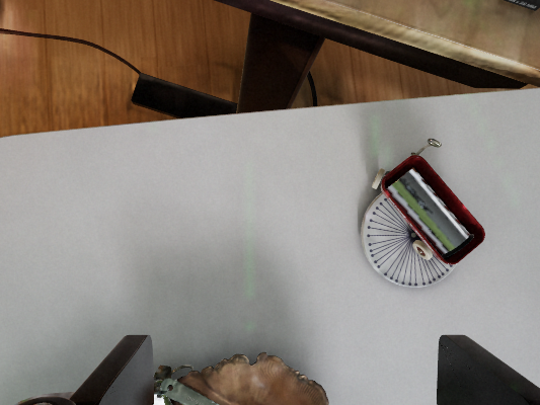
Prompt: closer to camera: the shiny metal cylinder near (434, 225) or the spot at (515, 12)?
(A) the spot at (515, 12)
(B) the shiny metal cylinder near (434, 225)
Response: B

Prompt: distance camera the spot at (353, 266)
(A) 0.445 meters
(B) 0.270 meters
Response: A

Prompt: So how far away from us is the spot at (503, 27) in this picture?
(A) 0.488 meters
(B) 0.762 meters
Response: A

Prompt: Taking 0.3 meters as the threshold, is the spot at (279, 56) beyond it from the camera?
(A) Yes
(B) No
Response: A

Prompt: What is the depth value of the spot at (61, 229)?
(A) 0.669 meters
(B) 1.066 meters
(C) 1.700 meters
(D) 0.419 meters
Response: D

